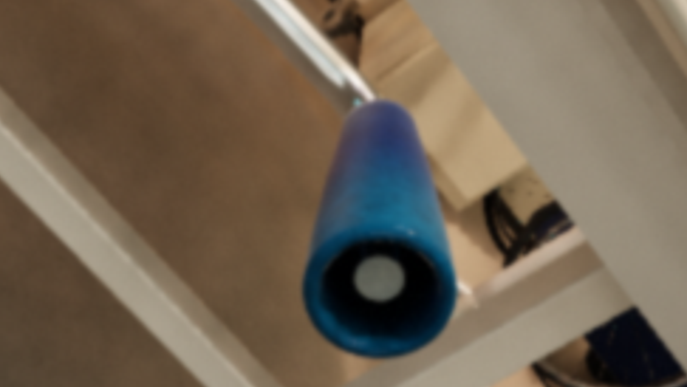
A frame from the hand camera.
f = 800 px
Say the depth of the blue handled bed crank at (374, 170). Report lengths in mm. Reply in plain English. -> 144mm from the camera.
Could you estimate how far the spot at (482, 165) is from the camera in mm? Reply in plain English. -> Roughly 1989mm from the viewpoint.
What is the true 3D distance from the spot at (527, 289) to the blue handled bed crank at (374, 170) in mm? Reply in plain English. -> That's roughly 410mm.
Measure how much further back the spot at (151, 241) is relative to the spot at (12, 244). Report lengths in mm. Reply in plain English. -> About 182mm further away.
